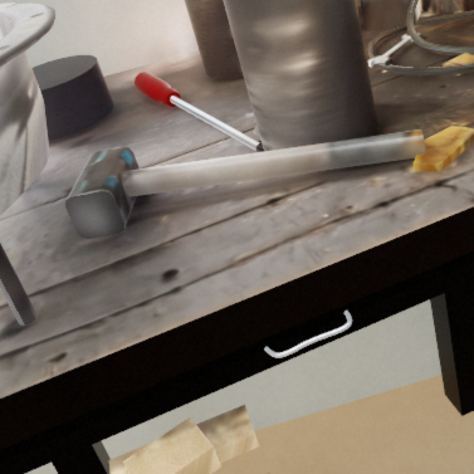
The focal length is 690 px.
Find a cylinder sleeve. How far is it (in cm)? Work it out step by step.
Pixel: (311, 28)
Endpoints: (235, 43), (360, 25)
Span in the image = sqrt((360 - 235)^2 + (43 - 25)^2) = 126 px
Real span: about 10.8 cm
Distance = focal length * real span / span in the image = 690 * 10.8 / 126 = 59.1 cm
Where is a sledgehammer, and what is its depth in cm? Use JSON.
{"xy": [104, 180], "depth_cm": 57.3}
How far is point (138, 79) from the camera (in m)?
0.846
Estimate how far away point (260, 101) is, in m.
0.605
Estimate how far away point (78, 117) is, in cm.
80.0
